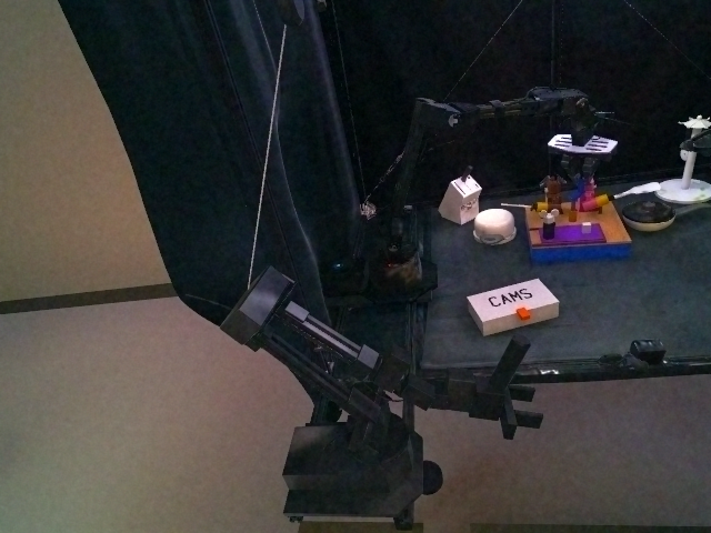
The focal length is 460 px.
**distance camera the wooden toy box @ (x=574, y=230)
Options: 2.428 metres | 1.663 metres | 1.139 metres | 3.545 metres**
1.139 metres

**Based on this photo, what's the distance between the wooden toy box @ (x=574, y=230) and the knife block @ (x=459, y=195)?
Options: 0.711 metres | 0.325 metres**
0.325 metres

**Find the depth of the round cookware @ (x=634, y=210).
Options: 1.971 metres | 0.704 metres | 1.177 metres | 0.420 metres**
1.177 metres

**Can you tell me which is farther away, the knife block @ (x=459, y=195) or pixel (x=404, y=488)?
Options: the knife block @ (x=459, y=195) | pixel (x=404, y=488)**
the knife block @ (x=459, y=195)

